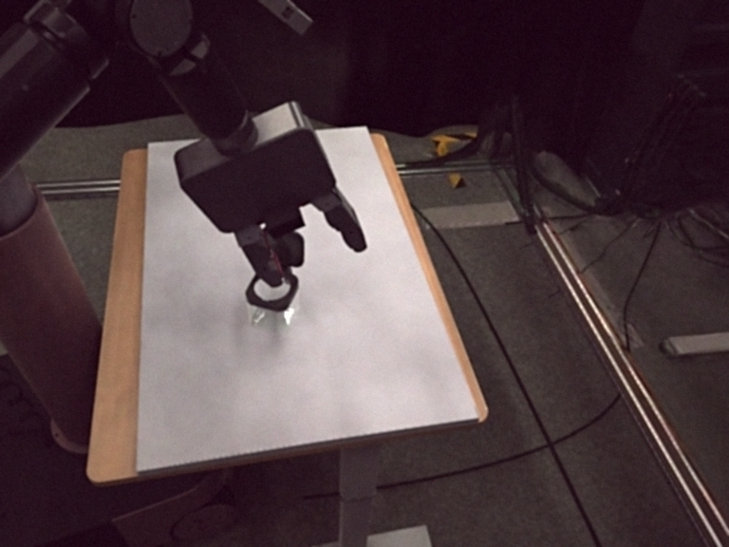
> What's the distance to the point at column 263, row 19 from the camera position? No need to be exact.
2.4 meters
> Which is more close to camera, the point at column 46, row 304 or the point at column 264, row 63?
The point at column 46, row 304
> How far back from the point at column 498, row 225 is the point at column 356, row 124 along the optical axis? No need to be exact.
0.4 meters
> which is deeper the point at column 717, row 60 or the point at column 539, row 149
The point at column 539, row 149
